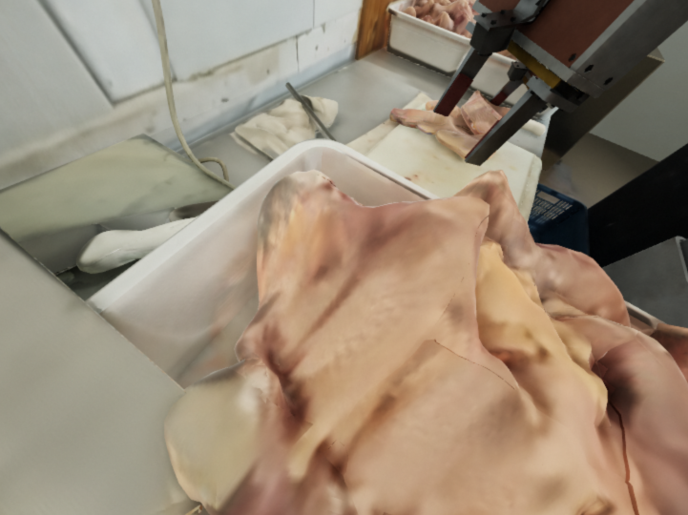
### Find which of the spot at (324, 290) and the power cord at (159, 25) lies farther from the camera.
The power cord at (159, 25)

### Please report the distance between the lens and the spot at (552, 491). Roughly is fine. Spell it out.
Seven centimetres

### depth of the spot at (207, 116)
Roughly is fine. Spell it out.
Thirty-nine centimetres

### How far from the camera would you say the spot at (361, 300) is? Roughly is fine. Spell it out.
Ten centimetres

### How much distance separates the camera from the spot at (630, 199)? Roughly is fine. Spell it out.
Ninety-nine centimetres

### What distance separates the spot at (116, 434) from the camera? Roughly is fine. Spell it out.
Nine centimetres

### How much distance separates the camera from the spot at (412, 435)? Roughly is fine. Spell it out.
Nine centimetres

